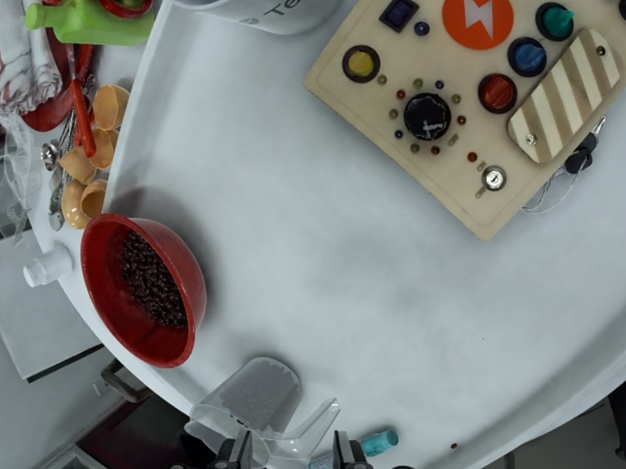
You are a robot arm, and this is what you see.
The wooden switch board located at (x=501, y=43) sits 164mm from the camera.
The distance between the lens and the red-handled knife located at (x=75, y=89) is 303mm.
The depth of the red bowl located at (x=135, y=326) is 371mm.
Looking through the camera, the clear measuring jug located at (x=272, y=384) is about 311mm away.
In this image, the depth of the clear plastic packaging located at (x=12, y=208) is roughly 446mm.
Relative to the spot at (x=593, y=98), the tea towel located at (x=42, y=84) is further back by 174mm.
